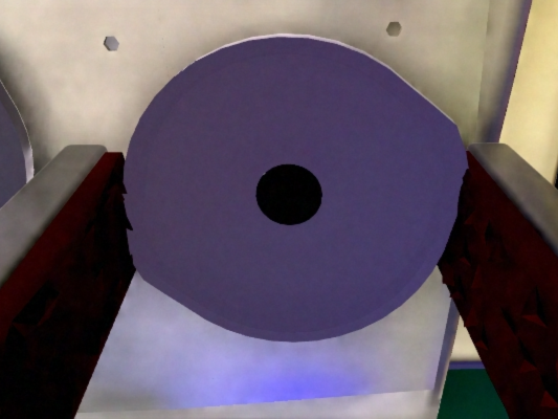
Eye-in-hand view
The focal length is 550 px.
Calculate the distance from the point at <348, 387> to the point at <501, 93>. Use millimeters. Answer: about 64 mm
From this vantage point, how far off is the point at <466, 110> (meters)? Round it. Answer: about 0.09 m
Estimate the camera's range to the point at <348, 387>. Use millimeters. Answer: about 112 mm
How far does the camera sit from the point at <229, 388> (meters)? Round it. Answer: about 0.11 m
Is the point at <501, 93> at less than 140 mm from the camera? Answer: yes
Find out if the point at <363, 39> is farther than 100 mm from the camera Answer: no
